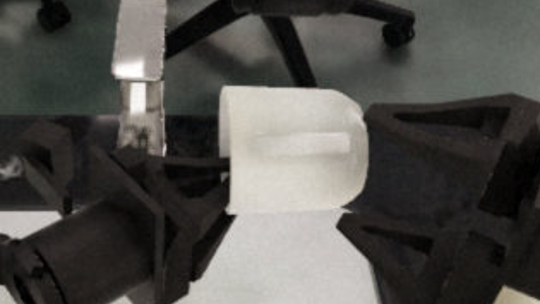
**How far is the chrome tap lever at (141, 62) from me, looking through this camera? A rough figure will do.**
I'd say 57 cm.

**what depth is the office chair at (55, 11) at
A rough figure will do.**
It's about 157 cm away.

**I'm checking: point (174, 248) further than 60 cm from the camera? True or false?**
false

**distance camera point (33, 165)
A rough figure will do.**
45 cm from the camera.

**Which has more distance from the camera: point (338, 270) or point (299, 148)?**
The farther one is point (338, 270).

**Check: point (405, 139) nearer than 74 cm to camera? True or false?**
true

